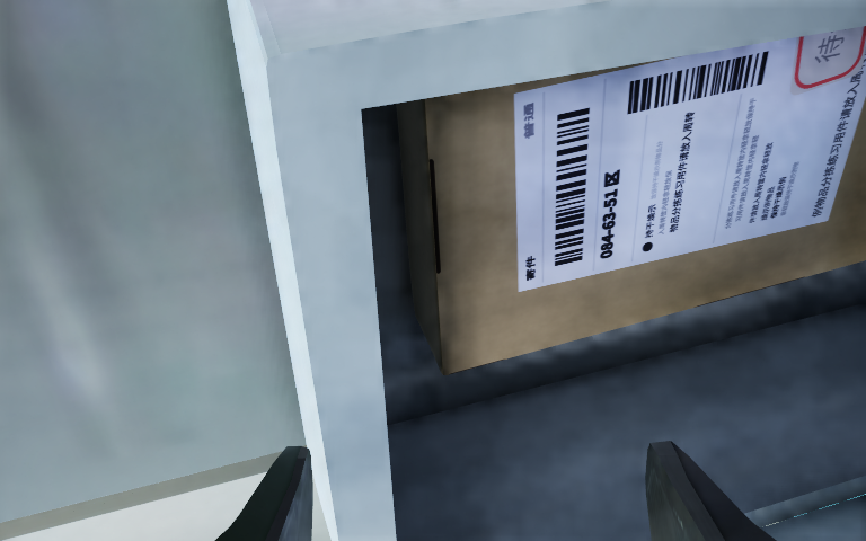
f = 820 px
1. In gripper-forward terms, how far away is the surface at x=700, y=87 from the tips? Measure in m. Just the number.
0.099
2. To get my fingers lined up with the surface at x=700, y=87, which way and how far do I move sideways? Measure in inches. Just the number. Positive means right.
+2.7
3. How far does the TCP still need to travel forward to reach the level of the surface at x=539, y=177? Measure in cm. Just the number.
9.3
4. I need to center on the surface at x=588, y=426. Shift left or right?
right
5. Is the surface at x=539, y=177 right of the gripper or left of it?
right
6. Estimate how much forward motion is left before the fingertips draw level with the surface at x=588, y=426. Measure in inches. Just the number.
6.1
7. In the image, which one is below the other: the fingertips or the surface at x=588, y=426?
the fingertips
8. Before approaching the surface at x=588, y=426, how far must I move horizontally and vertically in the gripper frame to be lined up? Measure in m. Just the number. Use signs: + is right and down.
+0.053, +0.067
